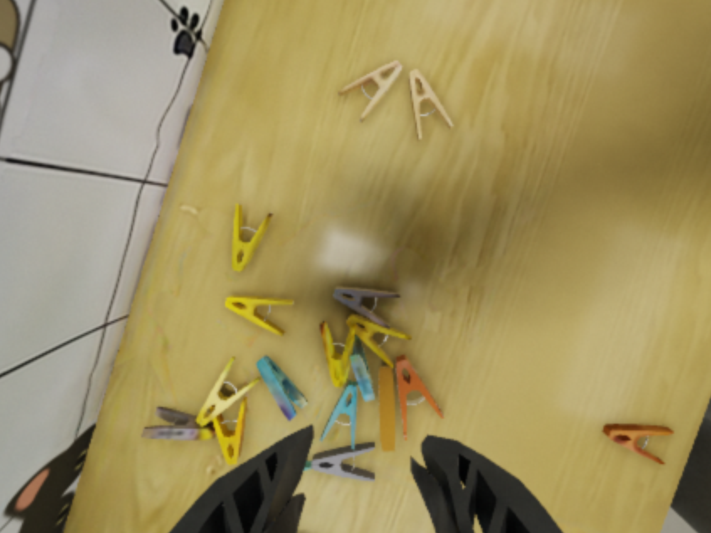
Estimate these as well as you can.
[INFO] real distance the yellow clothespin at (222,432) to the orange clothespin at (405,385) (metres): 0.160
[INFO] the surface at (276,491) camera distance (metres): 0.103
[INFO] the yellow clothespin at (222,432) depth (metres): 0.324
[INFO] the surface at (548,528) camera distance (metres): 0.087
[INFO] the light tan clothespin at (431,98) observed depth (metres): 0.272
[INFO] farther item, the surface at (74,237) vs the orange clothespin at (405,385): orange clothespin at (405,385)
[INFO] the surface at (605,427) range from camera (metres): 0.311
